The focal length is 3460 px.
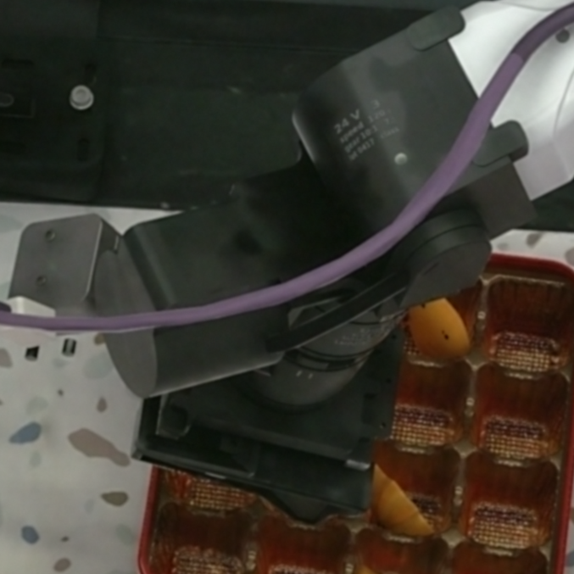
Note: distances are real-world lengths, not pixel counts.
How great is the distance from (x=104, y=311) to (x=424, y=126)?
0.152m

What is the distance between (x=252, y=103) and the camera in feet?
5.413

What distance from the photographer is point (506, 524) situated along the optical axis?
5.088 ft

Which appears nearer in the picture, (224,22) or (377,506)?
(377,506)

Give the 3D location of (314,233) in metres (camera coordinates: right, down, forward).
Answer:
(0.010, -0.020, 1.274)

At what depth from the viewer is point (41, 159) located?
1.622 meters

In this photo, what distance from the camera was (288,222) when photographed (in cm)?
127.4

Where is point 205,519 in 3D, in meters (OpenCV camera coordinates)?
(-0.036, 0.102, 1.517)

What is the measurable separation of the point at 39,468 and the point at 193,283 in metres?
0.339

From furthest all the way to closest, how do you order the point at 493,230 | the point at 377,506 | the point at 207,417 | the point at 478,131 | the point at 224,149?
the point at 224,149 > the point at 377,506 > the point at 207,417 > the point at 493,230 > the point at 478,131

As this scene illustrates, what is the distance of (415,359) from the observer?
1548 mm

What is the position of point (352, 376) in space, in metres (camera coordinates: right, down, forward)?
(0.026, 0.035, 1.368)

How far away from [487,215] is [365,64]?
7.1 centimetres

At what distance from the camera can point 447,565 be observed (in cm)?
150.2

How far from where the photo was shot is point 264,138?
5.386ft

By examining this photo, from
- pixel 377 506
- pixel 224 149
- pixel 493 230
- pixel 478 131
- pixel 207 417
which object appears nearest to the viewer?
pixel 478 131

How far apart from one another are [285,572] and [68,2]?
311 millimetres

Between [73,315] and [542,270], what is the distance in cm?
27.6

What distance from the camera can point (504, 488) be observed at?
5.066 ft

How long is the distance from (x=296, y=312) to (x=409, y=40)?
11.3cm

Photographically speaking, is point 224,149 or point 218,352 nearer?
point 218,352

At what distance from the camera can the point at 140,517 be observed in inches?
61.41

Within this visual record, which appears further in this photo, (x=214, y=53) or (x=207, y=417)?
(x=214, y=53)
